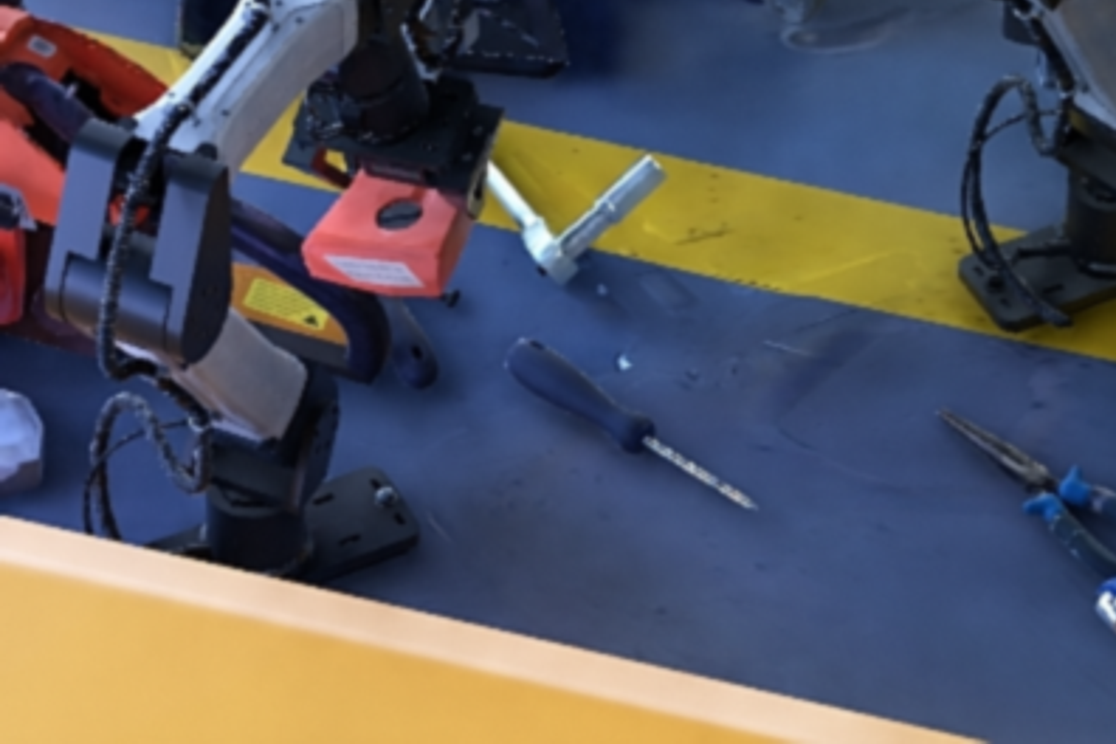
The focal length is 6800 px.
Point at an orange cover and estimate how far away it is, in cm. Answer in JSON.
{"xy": [370, 218], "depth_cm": 424.2}
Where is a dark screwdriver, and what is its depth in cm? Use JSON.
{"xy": [576, 387], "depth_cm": 435.2}
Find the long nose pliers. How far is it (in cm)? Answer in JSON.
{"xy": [1089, 545], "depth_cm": 427.9}
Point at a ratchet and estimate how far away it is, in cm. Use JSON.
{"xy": [562, 263], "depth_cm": 443.7}
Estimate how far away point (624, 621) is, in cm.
423.4
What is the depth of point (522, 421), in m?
4.366
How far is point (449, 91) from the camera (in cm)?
420.8
